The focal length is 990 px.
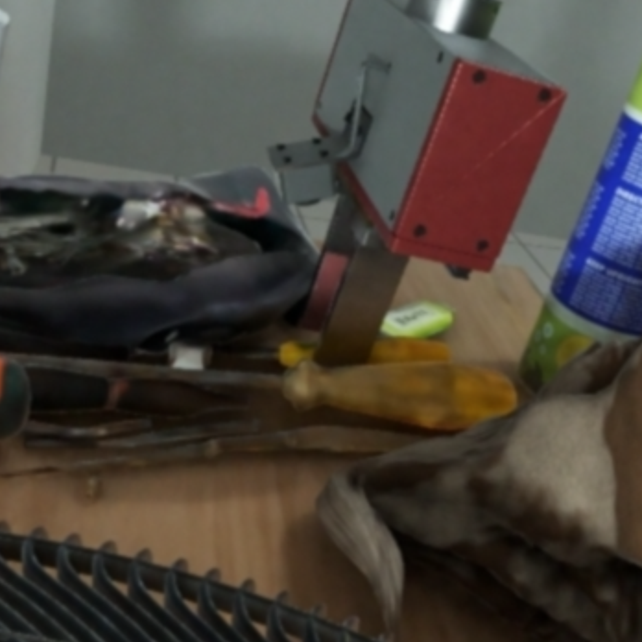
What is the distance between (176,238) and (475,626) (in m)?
0.267

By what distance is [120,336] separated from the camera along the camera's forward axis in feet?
1.424

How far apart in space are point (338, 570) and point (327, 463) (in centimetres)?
6.4

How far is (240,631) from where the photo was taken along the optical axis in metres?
0.214

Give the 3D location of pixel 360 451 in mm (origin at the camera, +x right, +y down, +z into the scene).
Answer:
(17, 55, 424)

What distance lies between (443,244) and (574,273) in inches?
5.18

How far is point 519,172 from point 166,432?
171 mm

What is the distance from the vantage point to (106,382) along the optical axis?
403mm

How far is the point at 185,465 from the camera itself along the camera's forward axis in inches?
15.44

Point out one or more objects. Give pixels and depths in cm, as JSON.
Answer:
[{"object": "dark purple pouch", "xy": [220, 303], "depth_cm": 43.4}, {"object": "crumpled cloth rag", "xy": [635, 484], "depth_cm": 28.4}, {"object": "long screwdriver", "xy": [469, 386], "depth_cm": 44.3}, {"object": "black fan", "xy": [2, 617], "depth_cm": 19.3}]

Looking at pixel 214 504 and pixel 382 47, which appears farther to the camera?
pixel 382 47

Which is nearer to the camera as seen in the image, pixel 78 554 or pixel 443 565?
pixel 78 554

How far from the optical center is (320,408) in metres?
0.451

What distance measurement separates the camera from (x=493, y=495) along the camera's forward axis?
1.059ft

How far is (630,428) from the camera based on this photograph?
29.1 cm

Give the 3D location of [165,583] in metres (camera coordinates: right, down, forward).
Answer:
(-0.036, 0.060, 0.229)

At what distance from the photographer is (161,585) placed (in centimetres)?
23.0

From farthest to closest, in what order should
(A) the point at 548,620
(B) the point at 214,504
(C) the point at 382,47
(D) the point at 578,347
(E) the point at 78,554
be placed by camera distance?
(D) the point at 578,347 → (C) the point at 382,47 → (B) the point at 214,504 → (A) the point at 548,620 → (E) the point at 78,554
